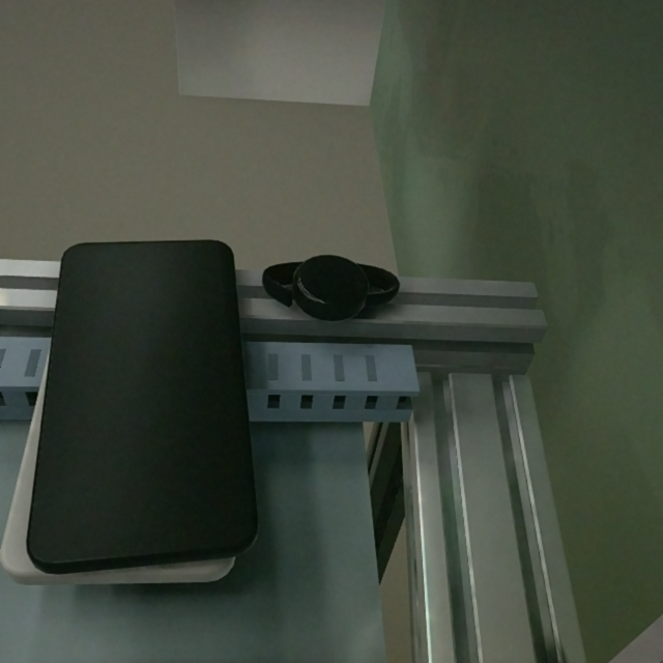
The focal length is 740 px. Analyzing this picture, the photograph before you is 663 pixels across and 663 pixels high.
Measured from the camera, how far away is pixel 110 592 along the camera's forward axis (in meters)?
0.273

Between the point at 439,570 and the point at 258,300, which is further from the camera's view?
the point at 258,300

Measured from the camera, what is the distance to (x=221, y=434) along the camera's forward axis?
0.268m

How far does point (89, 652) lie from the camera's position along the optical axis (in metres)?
0.258

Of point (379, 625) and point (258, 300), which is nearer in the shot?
point (379, 625)

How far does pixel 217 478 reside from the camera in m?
0.256

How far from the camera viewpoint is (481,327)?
336 millimetres

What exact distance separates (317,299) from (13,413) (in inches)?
5.33

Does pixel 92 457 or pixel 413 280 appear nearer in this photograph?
pixel 92 457

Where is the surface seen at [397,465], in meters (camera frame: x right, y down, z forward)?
(0.042, 0.086, 0.475)

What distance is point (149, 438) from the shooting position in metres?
0.263

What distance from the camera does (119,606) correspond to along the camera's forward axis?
0.270m

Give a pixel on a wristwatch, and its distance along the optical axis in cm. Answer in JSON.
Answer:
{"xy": [320, 282], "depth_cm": 32.4}

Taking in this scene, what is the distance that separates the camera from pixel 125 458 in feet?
0.844

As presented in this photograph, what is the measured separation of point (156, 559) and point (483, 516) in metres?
0.139

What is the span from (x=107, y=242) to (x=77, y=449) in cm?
10.6

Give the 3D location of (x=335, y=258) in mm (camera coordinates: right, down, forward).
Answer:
(2, -33, 335)

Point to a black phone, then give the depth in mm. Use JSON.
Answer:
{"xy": [184, 426], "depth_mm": 268}

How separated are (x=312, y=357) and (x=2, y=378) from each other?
12.6 centimetres
